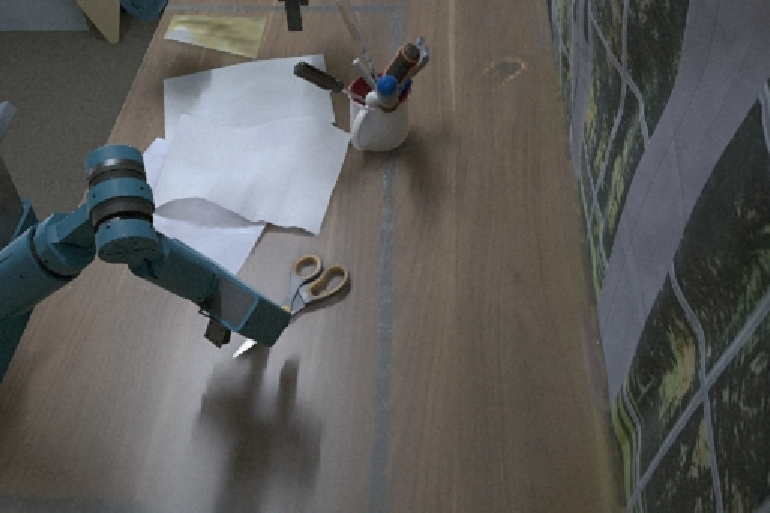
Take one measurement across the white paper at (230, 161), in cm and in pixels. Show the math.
Physical size: about 27.2 cm
Edge pixels: (169, 151), (337, 179)
Size in pixels = sqrt((337 - 169)^2 + (179 - 151)^2) = 170 px
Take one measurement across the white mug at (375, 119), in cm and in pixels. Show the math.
Physical size: about 9.2 cm
Edge pixels: (349, 121), (409, 118)
Size in pixels = sqrt((409 - 349)^2 + (121 - 118)^2) = 60 px
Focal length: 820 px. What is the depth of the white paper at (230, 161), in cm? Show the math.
Distance from the camera = focal length * physical size / size in pixels = 820 * 27.2 / 170 = 131.2 cm
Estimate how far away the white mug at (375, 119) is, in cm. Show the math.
Distance from the camera = focal length * physical size / size in pixels = 820 * 9.2 / 60 = 125.7 cm
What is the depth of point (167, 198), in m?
1.219
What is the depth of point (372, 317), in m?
1.069
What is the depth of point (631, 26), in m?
0.845
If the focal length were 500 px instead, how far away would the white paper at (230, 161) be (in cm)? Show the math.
Distance from the camera = focal length * physical size / size in pixels = 500 * 27.2 / 170 = 80.0 cm
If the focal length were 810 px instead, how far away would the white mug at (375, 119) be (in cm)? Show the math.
Distance from the camera = focal length * physical size / size in pixels = 810 * 9.2 / 60 = 124.2 cm
